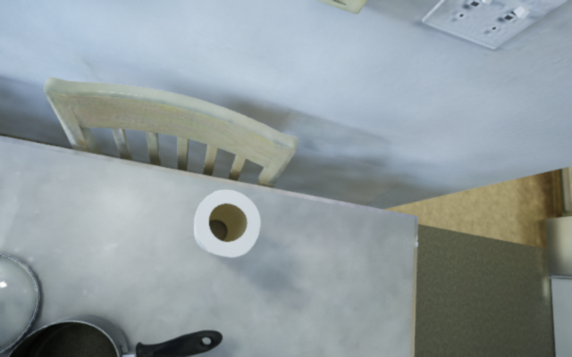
Pixel (35, 160) is at a depth of 0.614 m.
Of the two, the wooden chair seen at (159, 114) and the white paper towel roll seen at (231, 210), the one nearest the camera is the white paper towel roll.
Looking through the camera, pixel (97, 344) is about 0.575 m away.
The Euclidean distance from pixel (280, 345) to pixel (83, 277) measures 0.393 m.
